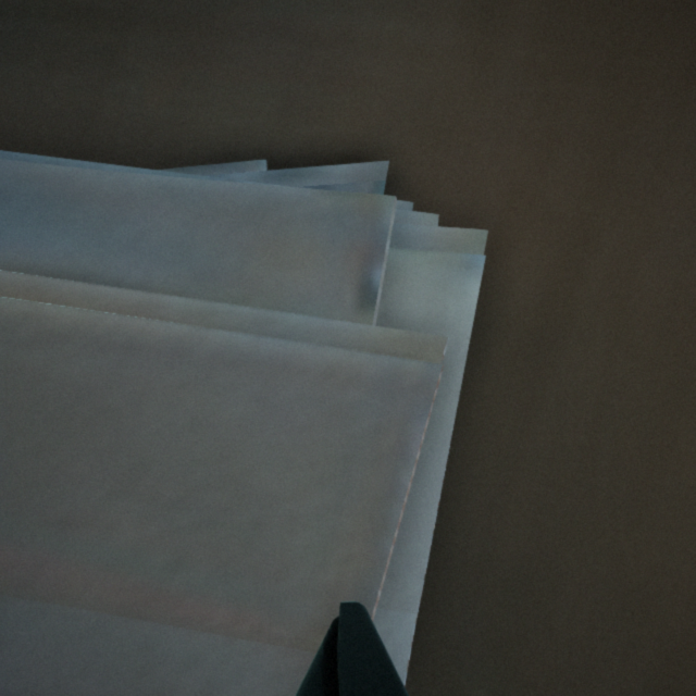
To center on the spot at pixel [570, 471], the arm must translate right.
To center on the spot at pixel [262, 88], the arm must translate left.
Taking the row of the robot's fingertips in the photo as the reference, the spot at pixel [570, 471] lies above it.
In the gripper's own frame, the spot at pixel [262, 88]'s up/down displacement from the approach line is 6.6 cm up.
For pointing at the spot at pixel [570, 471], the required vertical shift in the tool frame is down.
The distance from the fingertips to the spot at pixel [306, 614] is 2.1 cm.
